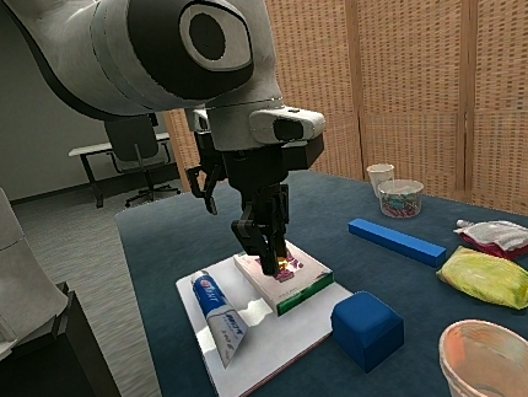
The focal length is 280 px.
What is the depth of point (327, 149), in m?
1.47
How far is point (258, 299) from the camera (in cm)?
45.7
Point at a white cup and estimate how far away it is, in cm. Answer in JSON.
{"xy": [484, 347], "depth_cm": 25.2}
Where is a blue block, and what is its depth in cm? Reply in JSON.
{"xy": [368, 345], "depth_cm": 31.1}
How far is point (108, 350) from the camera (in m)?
1.34
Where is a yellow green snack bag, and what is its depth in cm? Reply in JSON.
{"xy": [457, 272], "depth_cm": 40.8}
